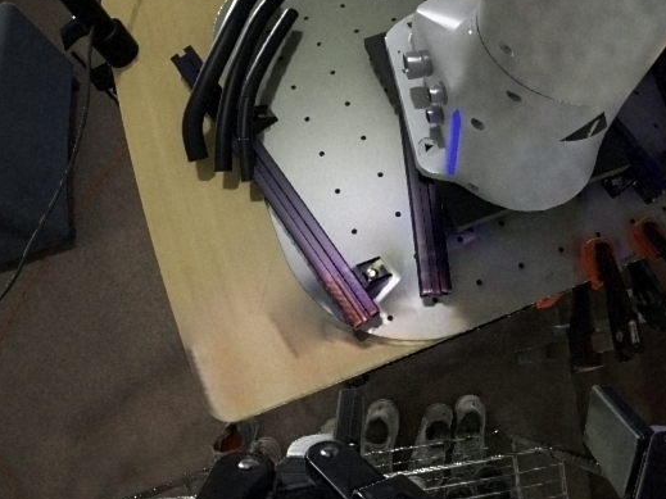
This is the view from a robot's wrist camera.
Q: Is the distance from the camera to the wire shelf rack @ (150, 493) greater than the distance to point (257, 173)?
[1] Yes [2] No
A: [1] Yes
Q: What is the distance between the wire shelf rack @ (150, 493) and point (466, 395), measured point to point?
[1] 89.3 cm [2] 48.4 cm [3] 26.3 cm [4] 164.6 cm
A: [1] 89.3 cm
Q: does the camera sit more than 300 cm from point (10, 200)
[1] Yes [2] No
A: [2] No
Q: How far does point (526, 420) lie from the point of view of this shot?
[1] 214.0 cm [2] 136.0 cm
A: [2] 136.0 cm
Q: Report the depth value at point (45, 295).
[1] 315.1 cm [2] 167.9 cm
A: [2] 167.9 cm
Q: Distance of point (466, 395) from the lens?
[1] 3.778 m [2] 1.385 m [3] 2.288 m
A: [2] 1.385 m
